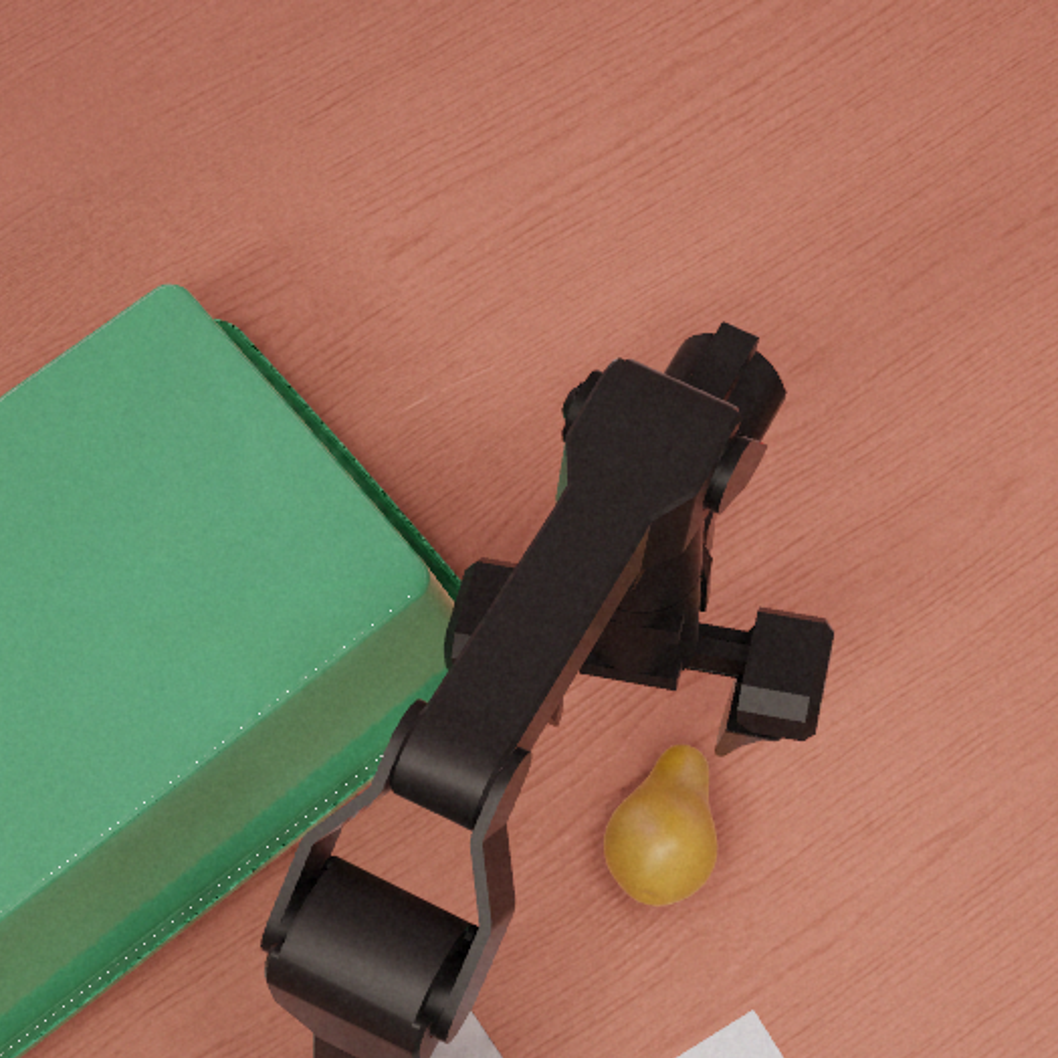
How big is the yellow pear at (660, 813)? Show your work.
Physical span: about 8.9 cm
Edges: (660, 755), (660, 906)
Span in the image = 906 - 755 = 151 px
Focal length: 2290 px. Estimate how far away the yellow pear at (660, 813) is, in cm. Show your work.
Distance from the camera = focal length * physical span / span in the image = 2290 * 8.9 / 151 = 135.0 cm
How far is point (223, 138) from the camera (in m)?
1.452
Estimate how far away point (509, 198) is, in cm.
144.1
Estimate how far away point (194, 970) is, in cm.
126.9
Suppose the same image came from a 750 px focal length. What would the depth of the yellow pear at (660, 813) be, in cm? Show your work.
Distance from the camera = focal length * physical span / span in the image = 750 * 8.9 / 151 = 44.2 cm
